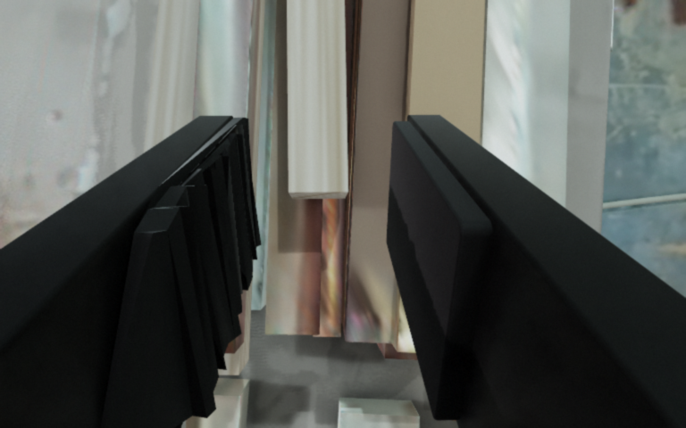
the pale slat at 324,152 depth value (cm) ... 15.2
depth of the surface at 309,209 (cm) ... 17.1
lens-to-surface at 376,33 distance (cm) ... 18.0
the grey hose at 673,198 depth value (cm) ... 110.0
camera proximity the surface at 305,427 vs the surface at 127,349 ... surface at 127,349
